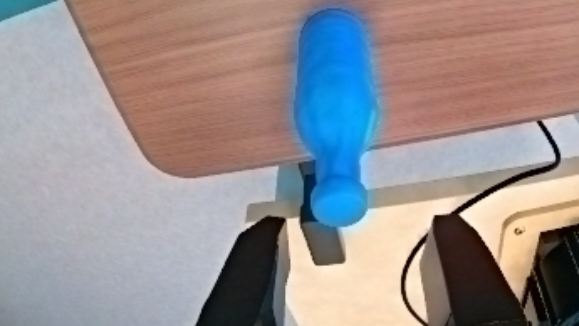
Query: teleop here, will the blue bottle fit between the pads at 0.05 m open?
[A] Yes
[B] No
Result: A
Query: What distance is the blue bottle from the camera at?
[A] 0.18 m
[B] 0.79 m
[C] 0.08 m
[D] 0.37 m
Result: A
